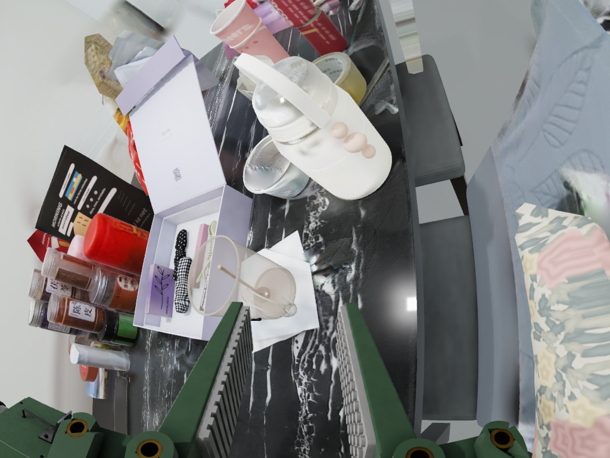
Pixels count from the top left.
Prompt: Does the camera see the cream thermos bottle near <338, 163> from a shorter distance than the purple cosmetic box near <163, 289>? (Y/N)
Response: Y

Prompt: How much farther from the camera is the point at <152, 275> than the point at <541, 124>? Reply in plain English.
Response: Behind the point at <541, 124>, at a greater camera distance, sits the point at <152, 275>, by 24.0 cm.

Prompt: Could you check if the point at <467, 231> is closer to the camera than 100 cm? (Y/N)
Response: Y

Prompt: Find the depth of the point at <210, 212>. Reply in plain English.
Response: The depth at the point at <210, 212> is 53.2 cm.

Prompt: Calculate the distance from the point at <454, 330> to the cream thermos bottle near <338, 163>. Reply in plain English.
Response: The distance separating the point at <454, 330> and the cream thermos bottle near <338, 163> is roughly 39.9 cm.

